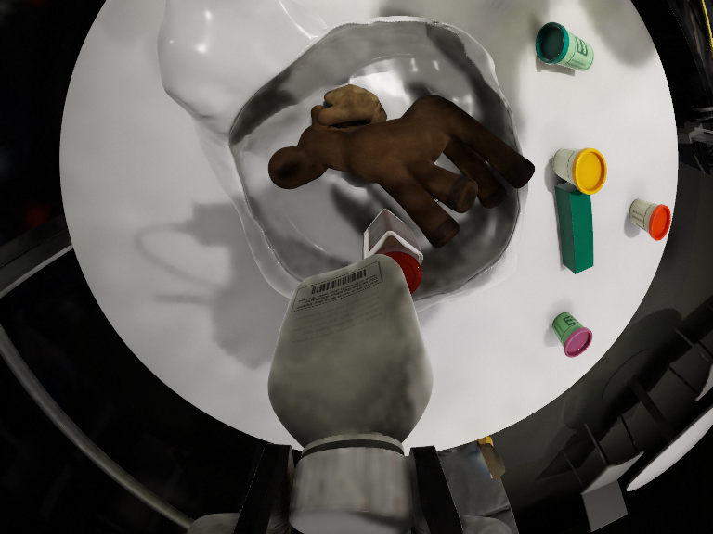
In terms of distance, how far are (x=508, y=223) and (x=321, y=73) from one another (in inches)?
9.40

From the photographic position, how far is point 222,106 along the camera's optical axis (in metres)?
0.177

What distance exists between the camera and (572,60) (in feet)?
0.702

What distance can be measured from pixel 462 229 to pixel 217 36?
0.971ft

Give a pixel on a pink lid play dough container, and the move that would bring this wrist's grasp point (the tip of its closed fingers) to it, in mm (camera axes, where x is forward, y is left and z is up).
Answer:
[570,325], offset (280, -305, -24)

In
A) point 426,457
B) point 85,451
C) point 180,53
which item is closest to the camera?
point 426,457

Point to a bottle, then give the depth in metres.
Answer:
(341,380), 0.084 metres

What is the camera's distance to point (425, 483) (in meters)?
0.060

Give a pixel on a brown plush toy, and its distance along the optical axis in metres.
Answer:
(415, 182), 0.246 metres

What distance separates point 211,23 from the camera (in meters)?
0.141

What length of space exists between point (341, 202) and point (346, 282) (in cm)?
21.1

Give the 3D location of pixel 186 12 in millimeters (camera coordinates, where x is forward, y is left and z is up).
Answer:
(129, 111, 165)

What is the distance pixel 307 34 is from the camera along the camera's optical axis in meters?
0.149

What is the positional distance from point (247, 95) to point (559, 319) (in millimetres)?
470

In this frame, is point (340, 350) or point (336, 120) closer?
point (340, 350)

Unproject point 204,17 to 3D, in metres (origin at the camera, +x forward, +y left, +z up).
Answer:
(0.137, 0.100, 0.165)

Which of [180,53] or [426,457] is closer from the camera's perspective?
[426,457]

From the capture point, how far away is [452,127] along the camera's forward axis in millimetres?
236

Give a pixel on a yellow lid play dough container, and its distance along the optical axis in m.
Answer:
[563, 163], 0.273 m

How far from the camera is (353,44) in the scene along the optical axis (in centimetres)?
22.9

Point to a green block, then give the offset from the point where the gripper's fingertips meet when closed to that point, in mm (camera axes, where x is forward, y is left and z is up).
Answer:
[580, 225], offset (220, -269, 109)

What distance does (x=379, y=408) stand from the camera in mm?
75
